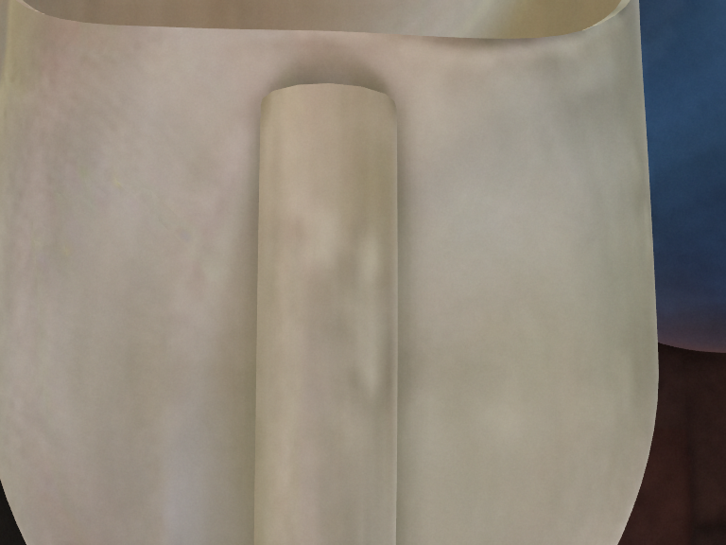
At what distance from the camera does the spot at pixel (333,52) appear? 150 millimetres
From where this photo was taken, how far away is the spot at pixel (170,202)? 163 millimetres
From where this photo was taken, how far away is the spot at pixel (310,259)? 143 millimetres
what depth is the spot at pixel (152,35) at 154 millimetres
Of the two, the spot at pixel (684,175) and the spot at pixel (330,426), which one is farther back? The spot at pixel (684,175)
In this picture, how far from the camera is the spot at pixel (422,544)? 176 millimetres
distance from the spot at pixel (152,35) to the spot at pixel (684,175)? 286 millimetres
